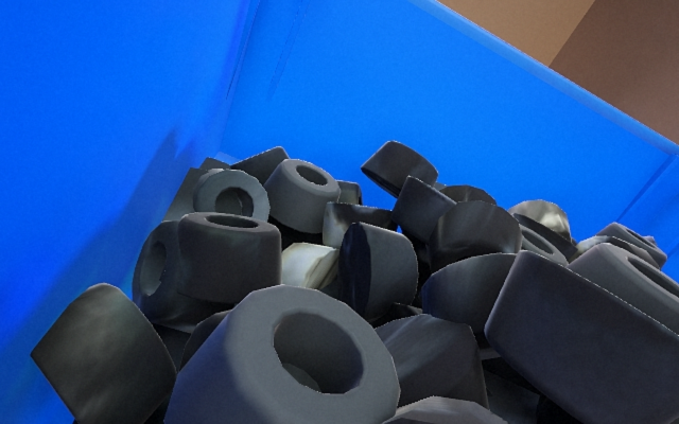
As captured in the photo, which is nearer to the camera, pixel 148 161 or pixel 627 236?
pixel 148 161

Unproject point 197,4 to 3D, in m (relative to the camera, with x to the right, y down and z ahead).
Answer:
(-0.022, -0.033, 0.064)

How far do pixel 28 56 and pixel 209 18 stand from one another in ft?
0.168

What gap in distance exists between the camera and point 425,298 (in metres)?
0.066

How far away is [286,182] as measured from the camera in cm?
10.5

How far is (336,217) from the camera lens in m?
0.104

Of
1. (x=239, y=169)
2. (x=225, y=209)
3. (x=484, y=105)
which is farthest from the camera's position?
(x=484, y=105)

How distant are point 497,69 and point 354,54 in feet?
0.161

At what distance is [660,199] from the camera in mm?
164

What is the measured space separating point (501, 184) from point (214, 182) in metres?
0.111

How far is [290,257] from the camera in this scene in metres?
0.103

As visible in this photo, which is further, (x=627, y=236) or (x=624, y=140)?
(x=624, y=140)

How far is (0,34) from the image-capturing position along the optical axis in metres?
0.025

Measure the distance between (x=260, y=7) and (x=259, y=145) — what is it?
0.044 m

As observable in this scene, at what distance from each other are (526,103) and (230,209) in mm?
110

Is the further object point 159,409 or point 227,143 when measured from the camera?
point 227,143

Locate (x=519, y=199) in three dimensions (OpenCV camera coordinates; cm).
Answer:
(7.1, -0.5, 16.0)

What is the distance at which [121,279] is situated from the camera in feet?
0.235

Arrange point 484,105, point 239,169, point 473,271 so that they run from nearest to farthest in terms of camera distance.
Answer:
1. point 473,271
2. point 239,169
3. point 484,105

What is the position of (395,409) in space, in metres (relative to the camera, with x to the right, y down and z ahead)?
(0.005, 0.018, 0.038)

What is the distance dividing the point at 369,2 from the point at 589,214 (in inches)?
4.73

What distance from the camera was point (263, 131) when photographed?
14.3cm

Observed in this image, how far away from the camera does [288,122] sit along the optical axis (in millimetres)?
142
